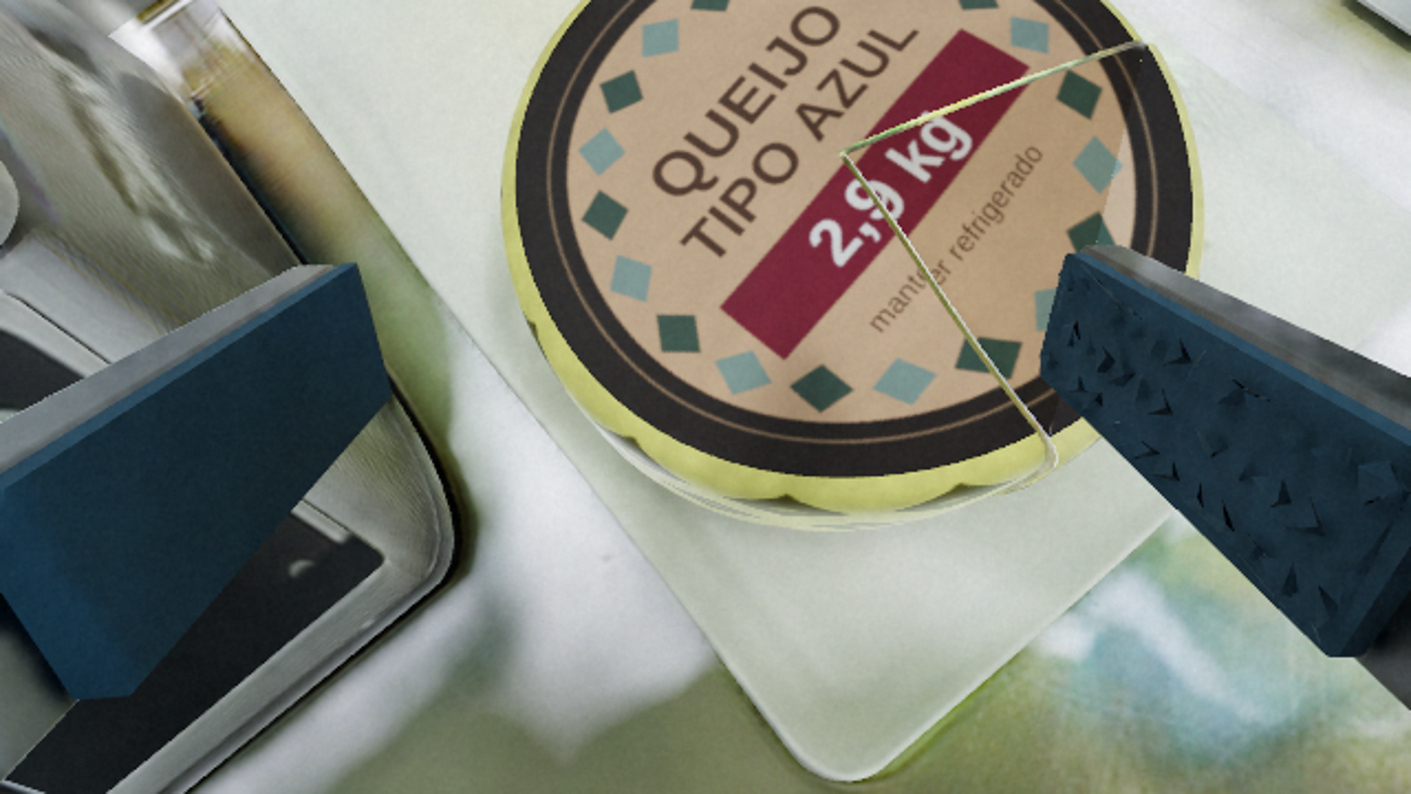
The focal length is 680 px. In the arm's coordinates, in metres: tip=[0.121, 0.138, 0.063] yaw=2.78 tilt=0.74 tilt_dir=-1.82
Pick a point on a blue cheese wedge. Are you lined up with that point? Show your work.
Blue cheese wedge: at (1050, 462)
Where the gripper would land, going straight down: (741, 434)
Error right in the picture ~ 0.079 m
Error up in the picture ~ -0.008 m
Picture right, in the arm's axes = (cos(yaw), sin(yaw)) = (cos(2.78), sin(2.78)) = (-0.935, 0.354)
Picture up, in the arm's axes = (-sin(yaw), cos(yaw)) = (-0.354, -0.935)
Move = error right * picture right + error up * picture up = 0.079 * (-0.935, 0.354) + (-0.008) * (-0.354, -0.935) = (-0.071, 0.035) m
New position = tip + move = (0.121, 0.138) + (-0.071, 0.035) = (0.050, 0.173) m
Distance to move = sqrt((-0.071)**2 + 0.035**2) = 0.079 m
Lined up (within 0.02 m)? 0.079 >= 0.02, so no
